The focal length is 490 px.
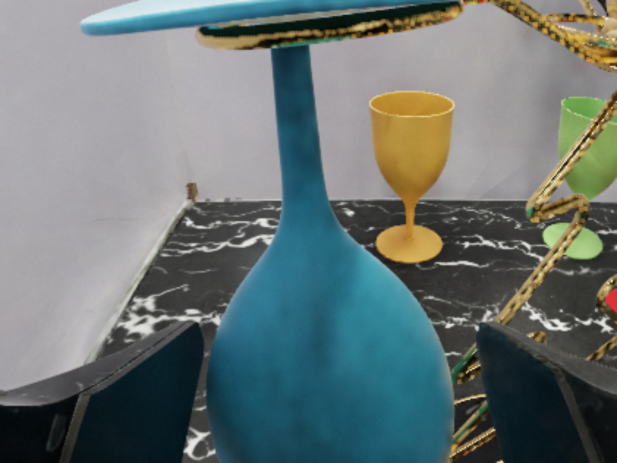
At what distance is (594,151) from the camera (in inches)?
16.44

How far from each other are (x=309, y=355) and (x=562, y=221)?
0.55m

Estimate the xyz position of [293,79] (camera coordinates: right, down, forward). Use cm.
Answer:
(-0.3, -2.9, 9.0)

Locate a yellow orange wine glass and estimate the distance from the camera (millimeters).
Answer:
[394, 117], 428 millimeters

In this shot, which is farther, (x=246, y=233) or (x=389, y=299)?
(x=246, y=233)

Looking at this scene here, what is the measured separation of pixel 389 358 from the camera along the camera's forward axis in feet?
0.36

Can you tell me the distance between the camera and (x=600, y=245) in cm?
49.9

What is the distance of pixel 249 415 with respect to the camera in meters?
0.11

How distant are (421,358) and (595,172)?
418mm

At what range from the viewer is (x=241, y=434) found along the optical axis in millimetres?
114

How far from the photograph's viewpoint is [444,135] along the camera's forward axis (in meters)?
0.44

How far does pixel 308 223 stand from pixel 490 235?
0.49 meters

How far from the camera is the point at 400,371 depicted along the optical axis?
11.0 cm

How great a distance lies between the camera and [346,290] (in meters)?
0.11

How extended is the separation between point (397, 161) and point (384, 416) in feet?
1.21

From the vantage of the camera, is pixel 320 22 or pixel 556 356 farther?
pixel 556 356

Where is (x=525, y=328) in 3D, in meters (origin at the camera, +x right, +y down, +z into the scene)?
(0.199, 0.090, 0.411)

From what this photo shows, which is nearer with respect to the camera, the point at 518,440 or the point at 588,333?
the point at 518,440
